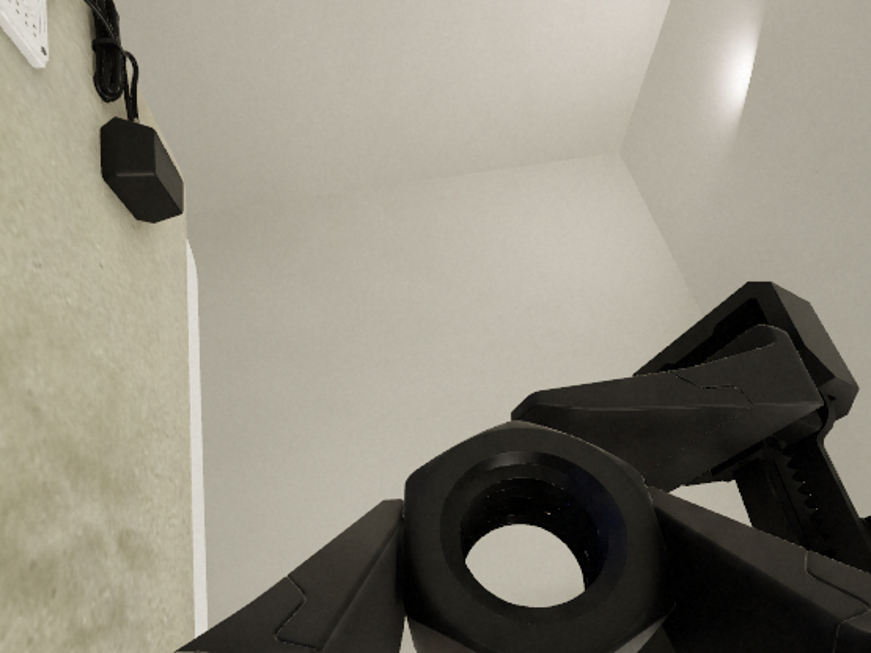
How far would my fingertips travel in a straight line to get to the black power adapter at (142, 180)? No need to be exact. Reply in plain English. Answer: The black power adapter at (142, 180) is 35 cm away.
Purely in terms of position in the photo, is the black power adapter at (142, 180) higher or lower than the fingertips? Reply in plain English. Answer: In the photo, the black power adapter at (142, 180) appears higher than the fingertips.
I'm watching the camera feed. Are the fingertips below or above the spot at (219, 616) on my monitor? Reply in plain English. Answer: The fingertips appear above the spot at (219, 616) in the photo.
